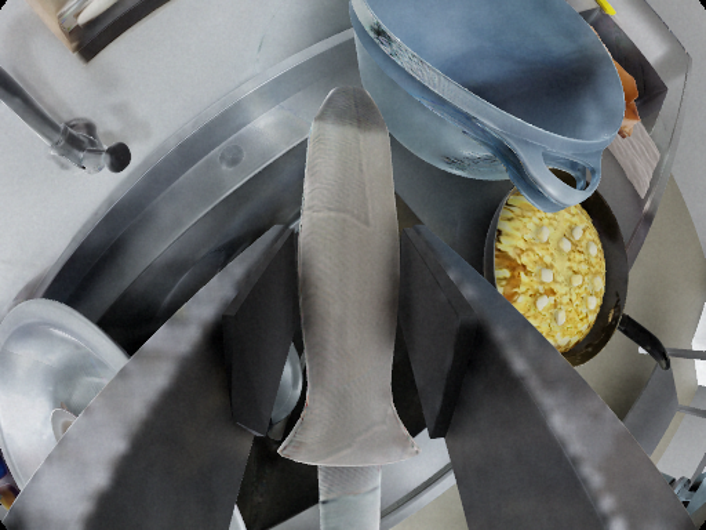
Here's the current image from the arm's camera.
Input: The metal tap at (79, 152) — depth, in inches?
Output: Approximately 6.9 inches.
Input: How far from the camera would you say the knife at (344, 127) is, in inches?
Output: Approximately 3.5 inches.
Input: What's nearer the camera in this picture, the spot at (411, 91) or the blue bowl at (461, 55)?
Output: The spot at (411, 91).
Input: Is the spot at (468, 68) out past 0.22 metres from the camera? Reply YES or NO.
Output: YES.
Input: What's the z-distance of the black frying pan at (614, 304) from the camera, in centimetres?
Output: Approximately 33.8 centimetres.
